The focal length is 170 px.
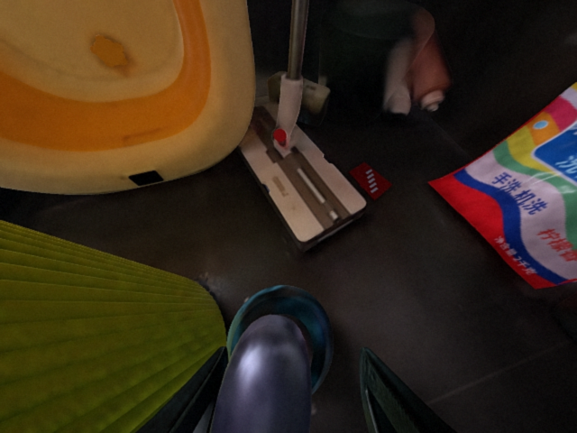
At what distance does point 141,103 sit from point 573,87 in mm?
716

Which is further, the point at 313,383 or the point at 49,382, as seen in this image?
the point at 313,383

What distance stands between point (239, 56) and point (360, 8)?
323mm

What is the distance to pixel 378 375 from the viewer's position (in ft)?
0.208

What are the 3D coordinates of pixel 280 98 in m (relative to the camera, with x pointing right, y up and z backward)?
(-0.013, 0.197, -0.286)

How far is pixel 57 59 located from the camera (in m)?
0.312

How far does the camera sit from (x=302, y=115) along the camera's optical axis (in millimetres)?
438

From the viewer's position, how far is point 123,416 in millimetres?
85

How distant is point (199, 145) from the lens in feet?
1.026

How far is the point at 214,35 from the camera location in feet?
0.701

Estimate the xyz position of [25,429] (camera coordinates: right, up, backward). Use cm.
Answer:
(-8.3, -6.7, -5.4)

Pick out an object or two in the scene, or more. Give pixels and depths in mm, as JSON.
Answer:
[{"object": "small red packet", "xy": [366, 172], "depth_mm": 385}, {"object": "dark green pail", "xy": [355, 69], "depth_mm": 341}, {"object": "flat mop", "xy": [299, 185], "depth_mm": 319}]

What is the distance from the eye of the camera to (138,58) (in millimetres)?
339

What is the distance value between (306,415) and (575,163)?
43.9 centimetres

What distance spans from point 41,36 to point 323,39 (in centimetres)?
49.7

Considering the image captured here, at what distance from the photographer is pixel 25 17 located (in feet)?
0.885

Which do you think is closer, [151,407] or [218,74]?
[151,407]

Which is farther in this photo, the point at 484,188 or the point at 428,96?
the point at 428,96
